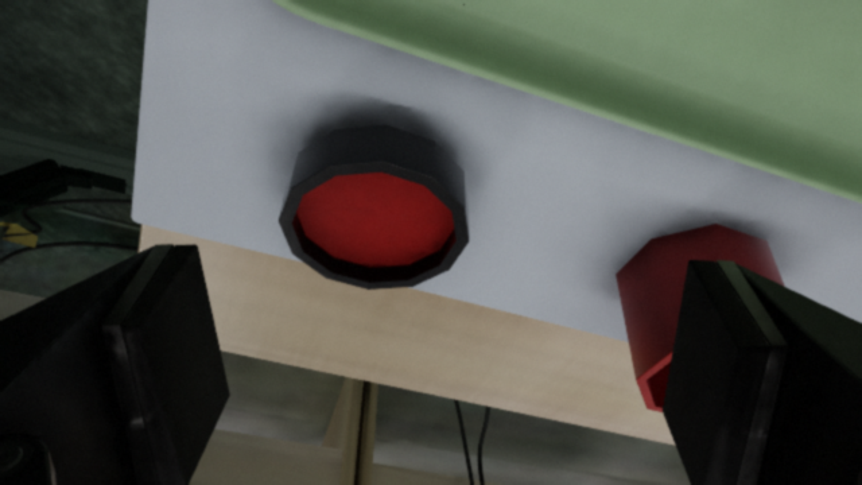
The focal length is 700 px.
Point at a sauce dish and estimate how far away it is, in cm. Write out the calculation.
Position in the image: (358, 202)
Endpoints: (281, 206), (468, 206)
Apparent size = 468 - 281 = 187 px
True size: about 4.9 cm
Depth = focal length * true size / apparent size = 700 * 4.9 / 187 = 18.3 cm
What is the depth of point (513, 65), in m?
0.158
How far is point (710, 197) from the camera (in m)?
0.205
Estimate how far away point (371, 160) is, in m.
0.170
